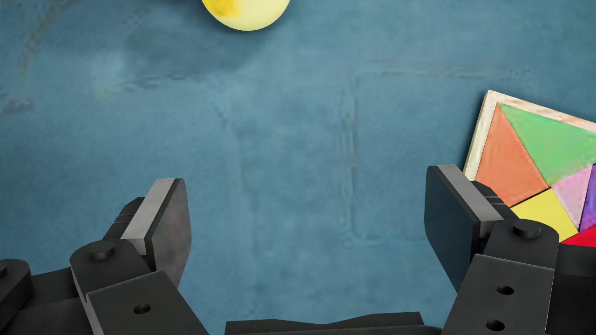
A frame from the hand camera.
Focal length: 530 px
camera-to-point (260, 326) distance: 0.08 meters
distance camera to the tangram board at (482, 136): 0.39 meters
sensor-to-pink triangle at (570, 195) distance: 0.38 meters
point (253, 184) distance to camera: 0.39 meters
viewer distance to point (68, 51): 0.42 meters
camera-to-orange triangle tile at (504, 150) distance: 0.39 meters
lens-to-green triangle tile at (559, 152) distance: 0.39 meters
